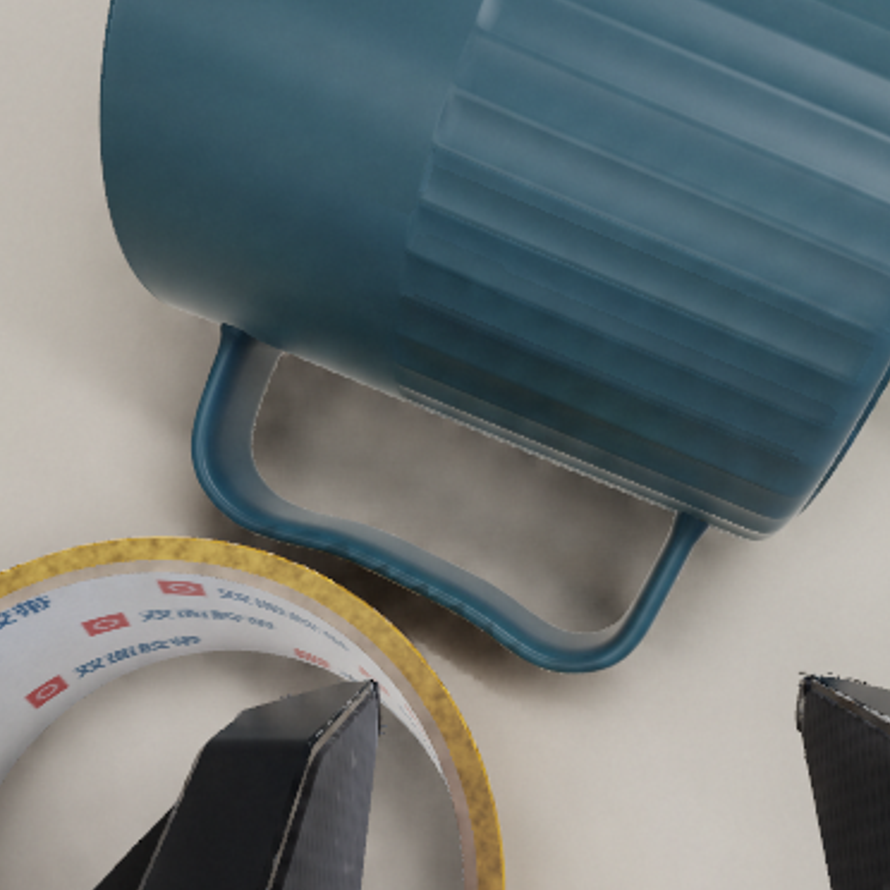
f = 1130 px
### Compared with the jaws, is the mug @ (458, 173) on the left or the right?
left

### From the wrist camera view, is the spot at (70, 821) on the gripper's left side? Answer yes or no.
yes

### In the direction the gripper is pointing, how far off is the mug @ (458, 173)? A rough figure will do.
4 cm

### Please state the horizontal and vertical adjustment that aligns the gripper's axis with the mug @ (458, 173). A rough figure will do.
left 1 cm, up 4 cm

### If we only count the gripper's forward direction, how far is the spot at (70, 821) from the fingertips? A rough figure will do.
5 cm

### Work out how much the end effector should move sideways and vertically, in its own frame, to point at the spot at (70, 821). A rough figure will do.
left 7 cm, down 5 cm

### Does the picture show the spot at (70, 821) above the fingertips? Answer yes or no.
no

